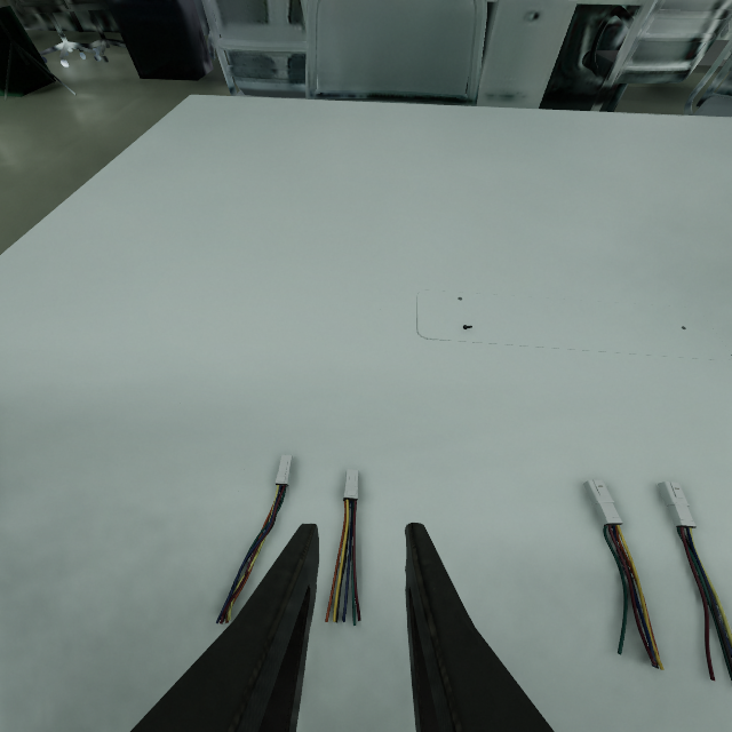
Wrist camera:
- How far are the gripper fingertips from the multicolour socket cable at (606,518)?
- About 7.3 inches from the multicolour socket cable at (606,518).
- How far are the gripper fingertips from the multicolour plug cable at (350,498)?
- About 4.4 inches from the multicolour plug cable at (350,498).
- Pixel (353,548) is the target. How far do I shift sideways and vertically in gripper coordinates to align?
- To line the gripper up with pixel (353,548) in its own frame, it should move 0.3 inches to the left and 3.6 inches down.
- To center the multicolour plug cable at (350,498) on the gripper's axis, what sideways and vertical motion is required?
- Aligning the claw with the multicolour plug cable at (350,498) in the gripper frame takes 0.4 inches to the left and 2.9 inches down.
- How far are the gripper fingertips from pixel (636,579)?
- About 7.6 inches from pixel (636,579).
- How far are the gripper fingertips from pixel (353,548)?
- About 4.3 inches from pixel (353,548).
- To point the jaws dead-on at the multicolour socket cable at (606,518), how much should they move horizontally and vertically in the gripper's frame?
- To center the multicolour socket cable at (606,518) on the tool axis, the gripper moves 5.9 inches to the right and 3.2 inches down.
